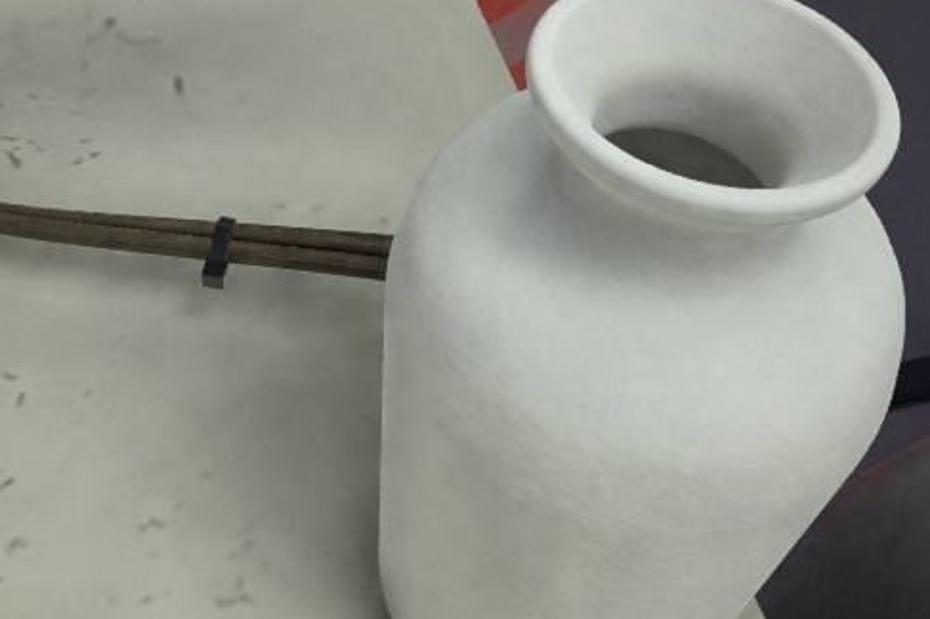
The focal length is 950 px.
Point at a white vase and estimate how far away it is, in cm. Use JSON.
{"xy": [604, 318], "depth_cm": 11.6}
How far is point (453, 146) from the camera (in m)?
0.140
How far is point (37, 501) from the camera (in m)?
0.211
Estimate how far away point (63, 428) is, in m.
0.224
